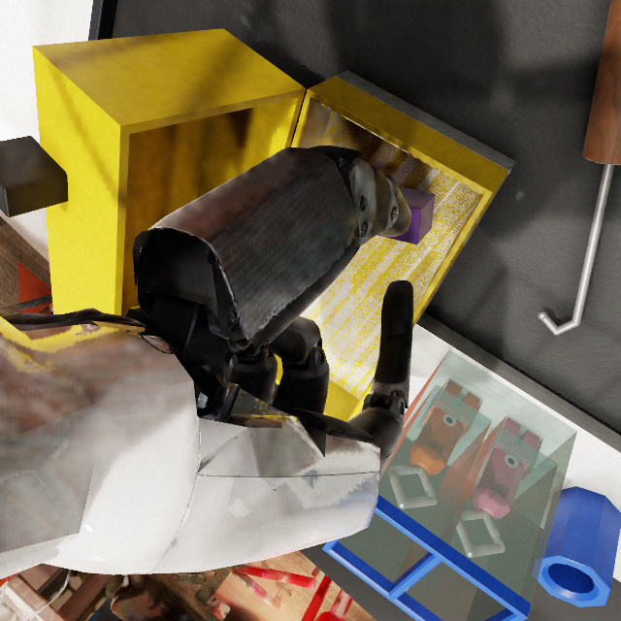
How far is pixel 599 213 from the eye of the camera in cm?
18.5

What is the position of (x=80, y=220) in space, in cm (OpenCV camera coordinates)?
(-7.7, -3.0, 18.6)

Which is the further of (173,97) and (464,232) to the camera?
(464,232)

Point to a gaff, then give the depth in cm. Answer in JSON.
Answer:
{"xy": [604, 124], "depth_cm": 16.5}

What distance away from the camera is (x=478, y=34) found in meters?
0.185

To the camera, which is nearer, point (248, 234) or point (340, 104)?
point (248, 234)

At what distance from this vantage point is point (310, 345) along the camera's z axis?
16.4 centimetres

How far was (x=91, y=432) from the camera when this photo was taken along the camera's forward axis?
0.242ft

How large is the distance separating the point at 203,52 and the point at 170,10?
73mm

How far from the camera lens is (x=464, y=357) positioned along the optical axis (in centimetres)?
24.2

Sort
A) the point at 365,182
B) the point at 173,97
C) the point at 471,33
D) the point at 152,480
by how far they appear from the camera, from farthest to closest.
the point at 471,33 → the point at 173,97 → the point at 365,182 → the point at 152,480

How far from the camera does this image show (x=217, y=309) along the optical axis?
8.8cm

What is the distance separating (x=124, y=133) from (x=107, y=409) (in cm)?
9.7

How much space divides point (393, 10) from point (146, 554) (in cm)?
18.9

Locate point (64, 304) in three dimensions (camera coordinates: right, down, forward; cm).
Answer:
(-10.1, -0.3, 22.8)

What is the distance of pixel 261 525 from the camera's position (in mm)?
92

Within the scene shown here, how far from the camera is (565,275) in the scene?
21.3 centimetres

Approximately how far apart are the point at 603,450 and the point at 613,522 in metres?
0.033
